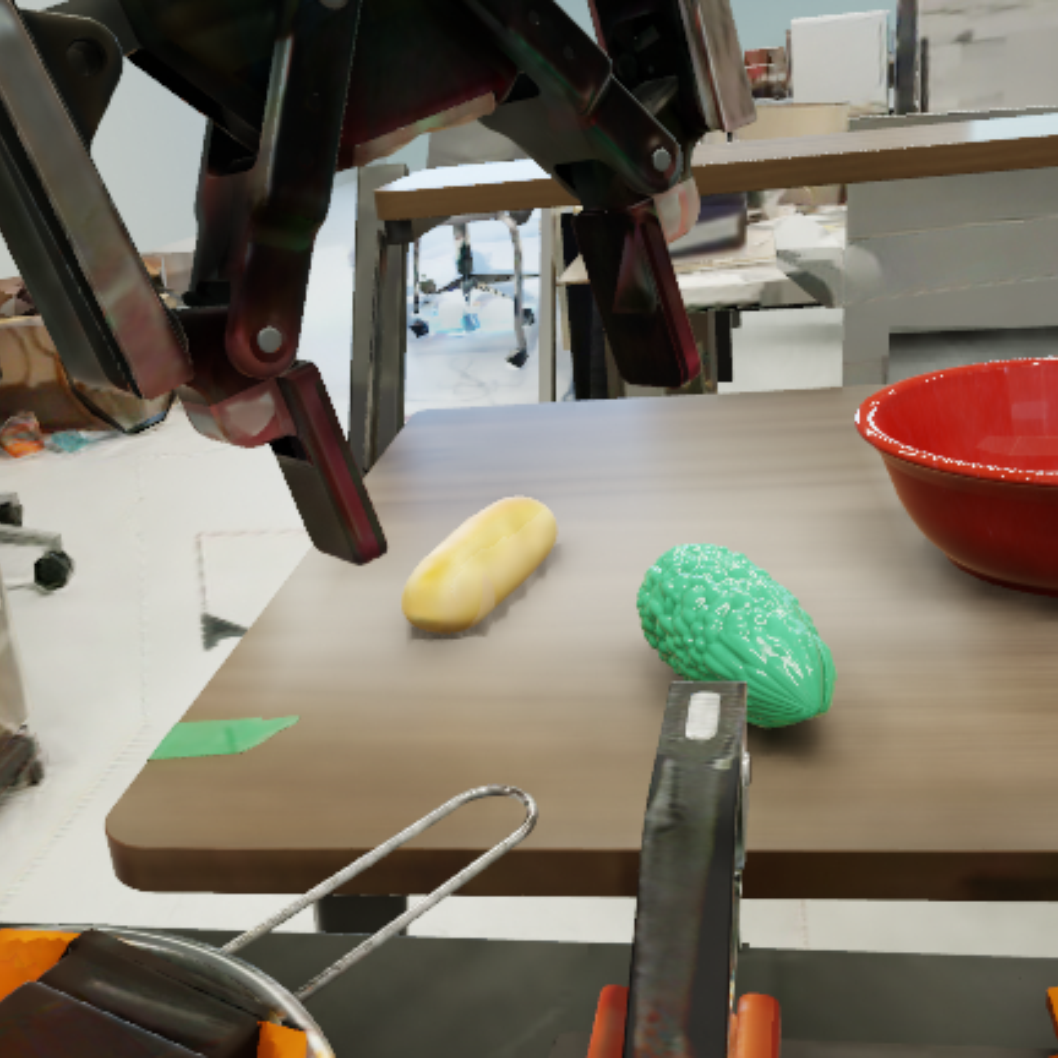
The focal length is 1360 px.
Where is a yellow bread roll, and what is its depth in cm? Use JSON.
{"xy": [449, 569], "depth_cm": 48.0}
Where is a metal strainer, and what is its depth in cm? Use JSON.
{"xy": [209, 956], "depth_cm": 24.1}
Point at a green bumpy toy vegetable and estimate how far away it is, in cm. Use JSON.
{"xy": [726, 637], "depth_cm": 38.7}
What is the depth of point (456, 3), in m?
0.23
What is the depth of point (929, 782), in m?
0.36
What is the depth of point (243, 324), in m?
0.22
